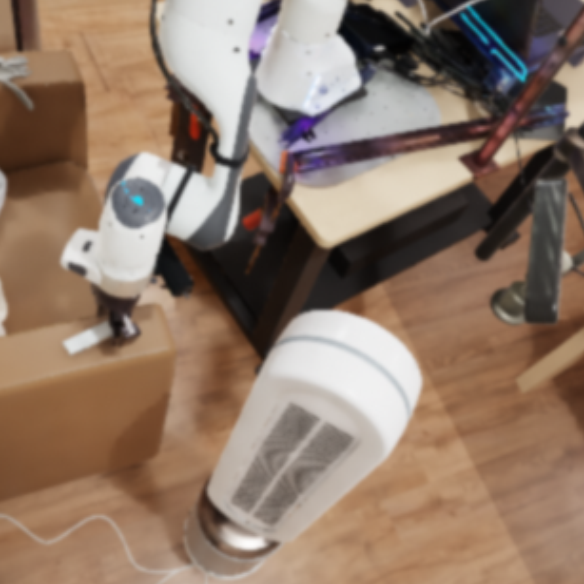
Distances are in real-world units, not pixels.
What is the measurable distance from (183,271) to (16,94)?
2.065ft

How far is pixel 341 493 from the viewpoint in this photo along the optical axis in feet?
3.446

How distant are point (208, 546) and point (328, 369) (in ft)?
2.632

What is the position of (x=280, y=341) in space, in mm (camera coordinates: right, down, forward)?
(-16, 67, 930)

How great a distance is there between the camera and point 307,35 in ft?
4.125

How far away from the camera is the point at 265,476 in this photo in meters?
1.175

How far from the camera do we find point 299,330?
0.910 meters

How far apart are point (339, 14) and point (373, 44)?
28.6 cm

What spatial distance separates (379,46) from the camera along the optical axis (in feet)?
4.975

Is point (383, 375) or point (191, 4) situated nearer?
point (191, 4)

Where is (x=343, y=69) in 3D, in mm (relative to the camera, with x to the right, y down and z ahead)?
(98, -432, 1388)

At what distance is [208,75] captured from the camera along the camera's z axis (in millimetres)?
849

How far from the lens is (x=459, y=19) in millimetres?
1591

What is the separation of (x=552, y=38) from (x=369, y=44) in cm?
39.8

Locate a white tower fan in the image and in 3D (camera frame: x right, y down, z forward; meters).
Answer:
(328, 398), at (0.044, 0.132, 0.855)

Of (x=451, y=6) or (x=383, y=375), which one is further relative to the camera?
(x=451, y=6)

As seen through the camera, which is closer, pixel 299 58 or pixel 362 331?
pixel 362 331

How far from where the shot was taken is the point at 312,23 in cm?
123.7
